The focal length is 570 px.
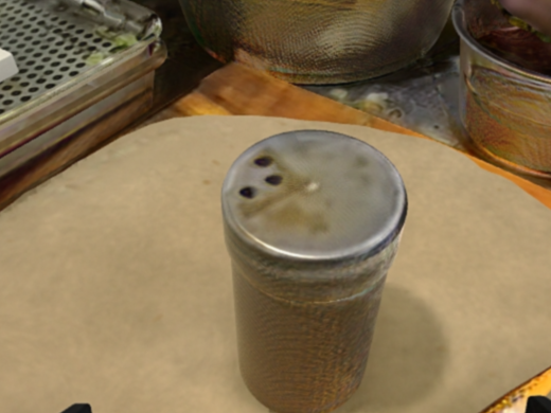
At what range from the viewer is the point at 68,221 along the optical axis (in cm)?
34.4

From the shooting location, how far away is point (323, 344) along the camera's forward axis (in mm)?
210

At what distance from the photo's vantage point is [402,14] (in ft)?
1.37

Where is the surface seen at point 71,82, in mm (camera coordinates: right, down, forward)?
(-123, -75, 352)

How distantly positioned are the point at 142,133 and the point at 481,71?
0.752 feet

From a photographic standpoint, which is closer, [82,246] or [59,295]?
[59,295]

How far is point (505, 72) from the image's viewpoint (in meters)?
0.34

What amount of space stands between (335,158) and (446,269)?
137 mm

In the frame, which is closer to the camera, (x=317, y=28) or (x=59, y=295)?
(x=59, y=295)

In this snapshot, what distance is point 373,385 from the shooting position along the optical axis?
26.5 centimetres

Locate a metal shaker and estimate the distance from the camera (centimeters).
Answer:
(290, 283), 18.2 centimeters

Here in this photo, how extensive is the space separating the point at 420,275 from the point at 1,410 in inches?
8.23

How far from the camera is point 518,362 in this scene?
269 millimetres

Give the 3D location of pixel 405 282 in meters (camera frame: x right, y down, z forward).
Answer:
(0.069, 0.040, 0.304)

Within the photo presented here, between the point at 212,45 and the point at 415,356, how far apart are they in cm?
31.0

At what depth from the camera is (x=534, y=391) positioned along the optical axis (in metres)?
0.23

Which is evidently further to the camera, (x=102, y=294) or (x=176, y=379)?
(x=102, y=294)

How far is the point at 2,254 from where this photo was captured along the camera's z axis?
32.8 cm
